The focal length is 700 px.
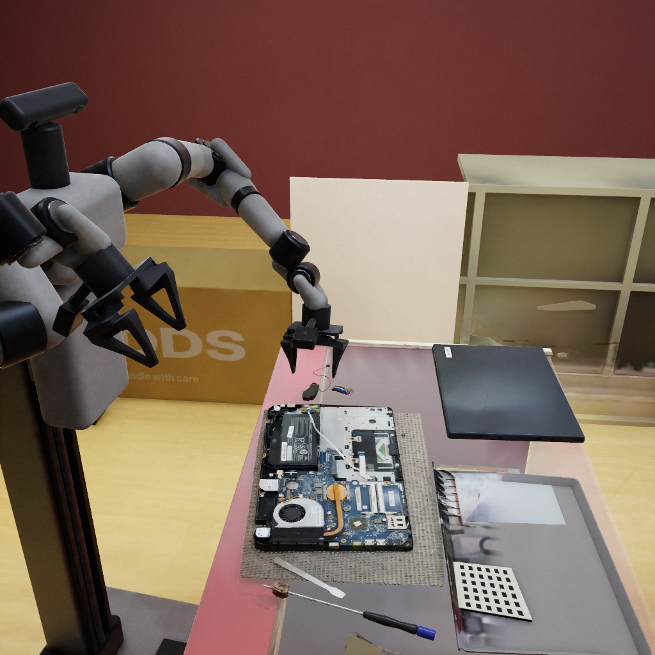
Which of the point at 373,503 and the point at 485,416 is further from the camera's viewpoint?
the point at 485,416

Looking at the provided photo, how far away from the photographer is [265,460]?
1233 millimetres

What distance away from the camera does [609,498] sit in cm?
245.8

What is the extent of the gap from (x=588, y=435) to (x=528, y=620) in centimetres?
202.3

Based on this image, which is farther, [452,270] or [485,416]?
[452,270]

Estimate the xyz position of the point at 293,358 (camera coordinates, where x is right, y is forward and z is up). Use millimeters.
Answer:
(-70, 1426, -64)

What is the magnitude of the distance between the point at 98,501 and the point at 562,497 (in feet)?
5.840

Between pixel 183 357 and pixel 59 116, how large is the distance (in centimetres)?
192.0

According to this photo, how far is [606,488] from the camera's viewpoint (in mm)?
2508

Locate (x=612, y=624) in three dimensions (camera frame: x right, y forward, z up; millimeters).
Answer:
(379, 926, -395)

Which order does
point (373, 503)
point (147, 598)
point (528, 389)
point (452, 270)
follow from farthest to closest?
point (452, 270), point (147, 598), point (528, 389), point (373, 503)

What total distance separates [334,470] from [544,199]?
1.686 meters

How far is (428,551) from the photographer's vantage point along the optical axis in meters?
1.045

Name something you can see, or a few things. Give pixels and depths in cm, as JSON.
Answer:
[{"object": "long screwdriver", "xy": [281, 593], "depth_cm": 96.0}, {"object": "open laptop chassis", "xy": [329, 508], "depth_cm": 111.0}, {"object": "metal pry spudger", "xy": [334, 591], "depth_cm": 97.2}, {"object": "black closed laptop", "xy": [479, 396], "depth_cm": 137.7}, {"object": "woven mat", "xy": [378, 557], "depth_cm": 103.3}, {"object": "laptop bottom cover", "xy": [517, 561], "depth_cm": 102.6}]

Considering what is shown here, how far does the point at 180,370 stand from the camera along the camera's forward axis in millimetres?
2935

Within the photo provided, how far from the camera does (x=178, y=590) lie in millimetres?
2083

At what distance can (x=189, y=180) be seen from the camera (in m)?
1.464

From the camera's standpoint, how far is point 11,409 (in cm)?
125.6
